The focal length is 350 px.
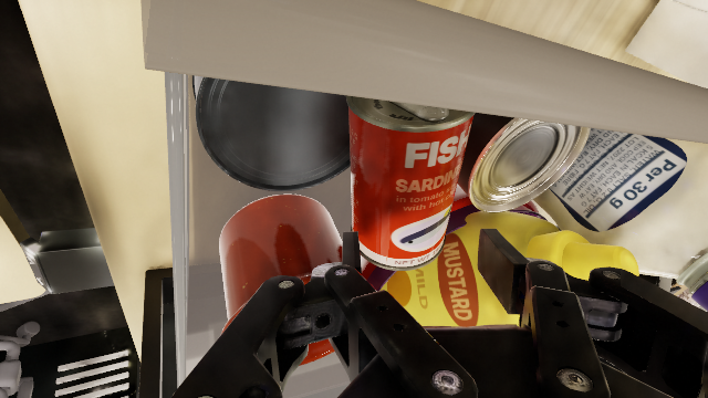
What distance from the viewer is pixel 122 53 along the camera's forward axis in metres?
0.16

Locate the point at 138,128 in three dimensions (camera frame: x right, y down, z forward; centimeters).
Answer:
(-11.1, -3.6, 18.3)

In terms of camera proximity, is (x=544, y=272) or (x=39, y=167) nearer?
(x=544, y=272)

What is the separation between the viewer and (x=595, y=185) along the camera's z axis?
18.1cm

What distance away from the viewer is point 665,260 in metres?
0.16

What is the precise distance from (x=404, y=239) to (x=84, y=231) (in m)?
0.26

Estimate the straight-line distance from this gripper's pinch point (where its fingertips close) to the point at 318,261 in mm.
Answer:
56

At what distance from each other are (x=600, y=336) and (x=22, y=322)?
1.98m

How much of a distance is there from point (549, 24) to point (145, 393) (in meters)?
0.33

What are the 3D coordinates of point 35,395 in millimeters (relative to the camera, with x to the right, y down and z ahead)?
(-1273, 786, 1420)

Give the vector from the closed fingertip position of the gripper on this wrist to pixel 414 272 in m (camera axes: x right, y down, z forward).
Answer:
(0.011, 0.027, 0.070)

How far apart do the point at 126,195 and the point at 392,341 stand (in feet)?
0.63

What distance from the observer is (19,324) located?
143.0cm

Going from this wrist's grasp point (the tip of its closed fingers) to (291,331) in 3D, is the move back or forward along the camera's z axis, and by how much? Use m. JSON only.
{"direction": "back", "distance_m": 0.055}

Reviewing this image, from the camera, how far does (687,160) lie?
0.16 meters

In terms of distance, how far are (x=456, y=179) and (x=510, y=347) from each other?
0.09 metres

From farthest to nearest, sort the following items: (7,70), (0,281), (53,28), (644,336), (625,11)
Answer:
(7,70) → (0,281) → (625,11) → (53,28) → (644,336)

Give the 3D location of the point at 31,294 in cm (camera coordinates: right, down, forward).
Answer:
(-28.4, 8.4, 31.2)

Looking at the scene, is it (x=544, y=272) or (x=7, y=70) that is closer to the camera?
(x=544, y=272)

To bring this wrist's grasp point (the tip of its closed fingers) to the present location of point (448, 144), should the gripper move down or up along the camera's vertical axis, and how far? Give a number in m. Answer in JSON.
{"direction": "up", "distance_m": 0.044}

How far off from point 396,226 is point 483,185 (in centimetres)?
5.2

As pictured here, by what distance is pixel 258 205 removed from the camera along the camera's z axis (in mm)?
222

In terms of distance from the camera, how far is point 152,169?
0.20 meters

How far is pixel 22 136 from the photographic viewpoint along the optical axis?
0.96 m

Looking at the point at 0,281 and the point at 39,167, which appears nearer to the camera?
the point at 0,281

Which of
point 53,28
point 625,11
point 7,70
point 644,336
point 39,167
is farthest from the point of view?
point 39,167

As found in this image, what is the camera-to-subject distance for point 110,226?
0.22 m
